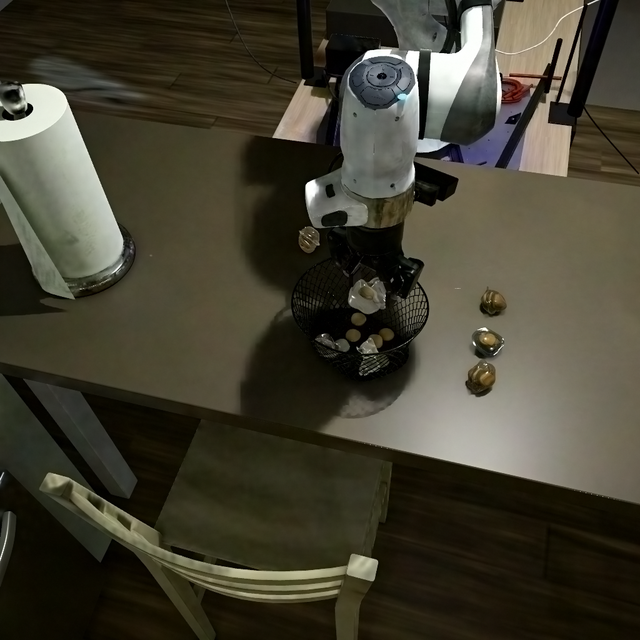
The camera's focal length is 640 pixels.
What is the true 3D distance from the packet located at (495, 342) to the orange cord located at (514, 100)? About 840 millimetres.
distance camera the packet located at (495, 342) About 976 millimetres.
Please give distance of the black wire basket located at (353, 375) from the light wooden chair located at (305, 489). About 315 millimetres.
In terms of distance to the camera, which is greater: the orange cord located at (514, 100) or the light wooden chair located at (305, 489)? The orange cord.
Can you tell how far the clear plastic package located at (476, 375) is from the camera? About 940 millimetres.
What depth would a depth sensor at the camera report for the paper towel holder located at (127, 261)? About 1126 millimetres.
